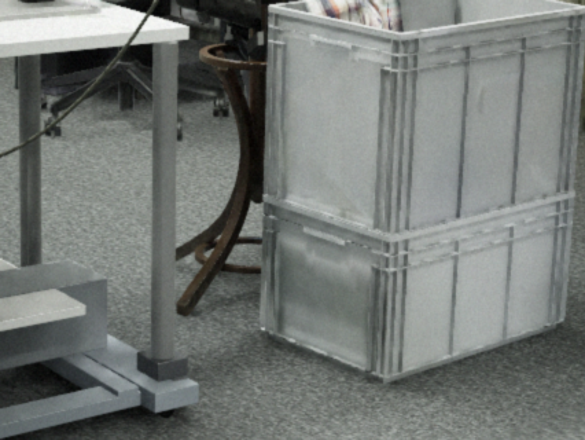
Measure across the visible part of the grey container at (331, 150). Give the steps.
True size: about 69.9 cm
Edges: (265, 117), (579, 117)
Size in the image = 579 - 265 = 314 px
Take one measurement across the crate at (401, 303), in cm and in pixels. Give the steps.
True size: about 70.0 cm
Edges: (260, 290), (567, 285)
Size in the image = sqrt((567 - 260)^2 + (290 - 285)^2) = 307 px
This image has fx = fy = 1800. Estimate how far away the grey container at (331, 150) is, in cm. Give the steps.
Distance = focal length * true size / size in the image = 1800 * 69.9 / 314 = 400.7 cm
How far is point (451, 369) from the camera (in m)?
3.84
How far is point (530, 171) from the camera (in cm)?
391.8
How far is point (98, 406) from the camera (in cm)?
342.6
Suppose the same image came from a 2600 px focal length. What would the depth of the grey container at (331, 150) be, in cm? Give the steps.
Distance = focal length * true size / size in the image = 2600 * 69.9 / 314 = 578.8 cm
